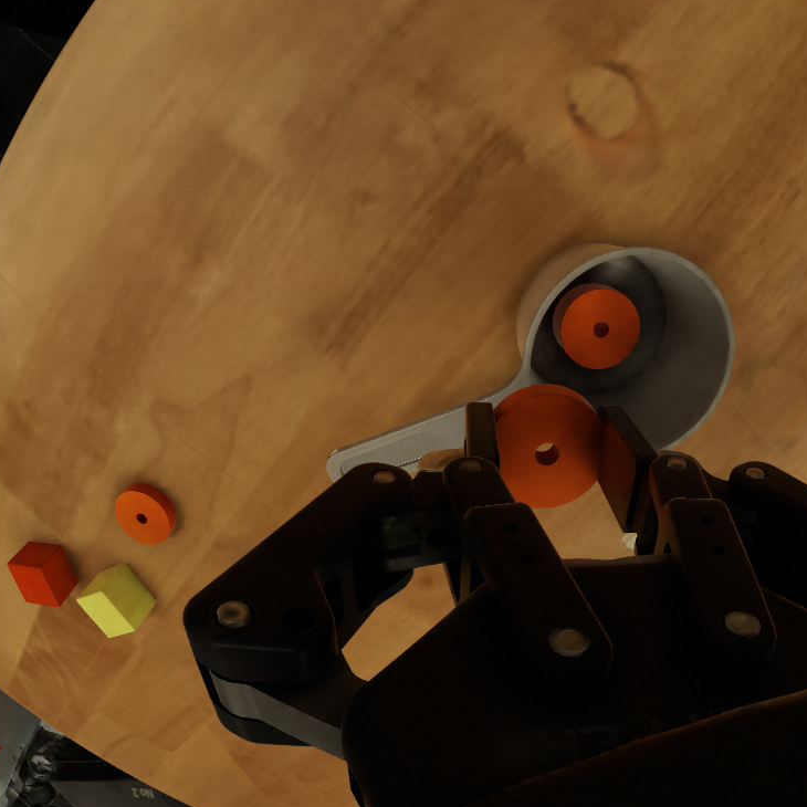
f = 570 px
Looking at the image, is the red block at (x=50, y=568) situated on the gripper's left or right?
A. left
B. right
A
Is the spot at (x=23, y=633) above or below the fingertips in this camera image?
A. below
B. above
A
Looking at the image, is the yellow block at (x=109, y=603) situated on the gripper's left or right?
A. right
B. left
B
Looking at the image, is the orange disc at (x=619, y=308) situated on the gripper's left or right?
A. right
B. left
A
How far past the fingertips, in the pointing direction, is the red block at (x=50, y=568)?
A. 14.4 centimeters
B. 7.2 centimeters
B
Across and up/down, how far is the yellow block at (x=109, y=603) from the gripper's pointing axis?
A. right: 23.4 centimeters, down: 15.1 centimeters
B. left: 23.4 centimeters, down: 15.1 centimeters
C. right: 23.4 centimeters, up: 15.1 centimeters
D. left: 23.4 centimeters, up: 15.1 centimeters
B
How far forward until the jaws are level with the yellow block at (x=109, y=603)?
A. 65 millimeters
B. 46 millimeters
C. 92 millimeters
A
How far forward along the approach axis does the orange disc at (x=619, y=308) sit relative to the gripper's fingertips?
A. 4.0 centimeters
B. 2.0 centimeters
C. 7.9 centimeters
C
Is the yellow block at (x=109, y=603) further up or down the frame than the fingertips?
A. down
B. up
A
